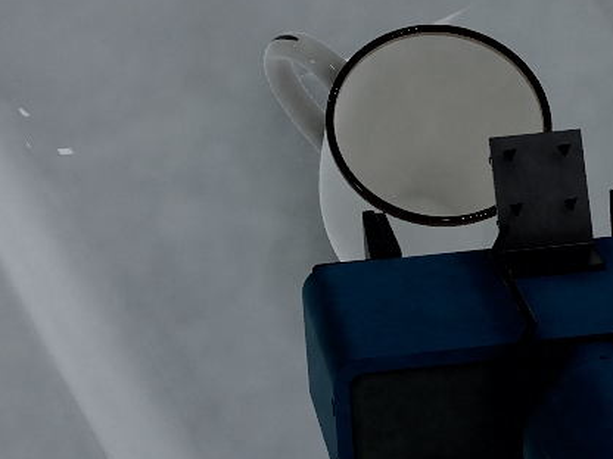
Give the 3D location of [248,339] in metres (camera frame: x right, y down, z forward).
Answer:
(-0.021, 0.040, 1.161)

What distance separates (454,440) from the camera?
2.859ft

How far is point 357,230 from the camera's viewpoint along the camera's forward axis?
110.7 centimetres

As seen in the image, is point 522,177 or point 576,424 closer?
point 576,424

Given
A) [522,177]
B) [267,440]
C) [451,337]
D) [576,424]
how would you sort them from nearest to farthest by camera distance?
[576,424] < [451,337] < [522,177] < [267,440]

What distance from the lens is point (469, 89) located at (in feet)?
3.744

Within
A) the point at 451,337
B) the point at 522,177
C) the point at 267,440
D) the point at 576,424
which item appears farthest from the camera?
the point at 267,440

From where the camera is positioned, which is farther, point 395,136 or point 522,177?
point 395,136

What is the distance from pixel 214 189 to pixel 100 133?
47 mm

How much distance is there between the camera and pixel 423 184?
1183 millimetres

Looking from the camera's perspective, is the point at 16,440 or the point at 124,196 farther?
the point at 124,196

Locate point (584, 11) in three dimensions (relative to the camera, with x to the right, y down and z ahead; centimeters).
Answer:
(10.5, -8.3, 121.9)

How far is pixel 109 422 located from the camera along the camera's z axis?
1043 mm

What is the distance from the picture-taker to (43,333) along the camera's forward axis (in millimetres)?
1022

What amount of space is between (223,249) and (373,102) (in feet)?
0.271

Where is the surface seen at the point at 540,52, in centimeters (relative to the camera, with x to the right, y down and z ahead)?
(8.8, -6.7, 121.4)

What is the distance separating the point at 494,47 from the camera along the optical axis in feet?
3.644

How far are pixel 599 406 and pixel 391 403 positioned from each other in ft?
0.232

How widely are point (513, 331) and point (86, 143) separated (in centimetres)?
35.3

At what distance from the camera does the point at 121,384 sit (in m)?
1.110

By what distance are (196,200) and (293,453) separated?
108mm

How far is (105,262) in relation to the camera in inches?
46.12

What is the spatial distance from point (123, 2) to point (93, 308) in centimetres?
12.2
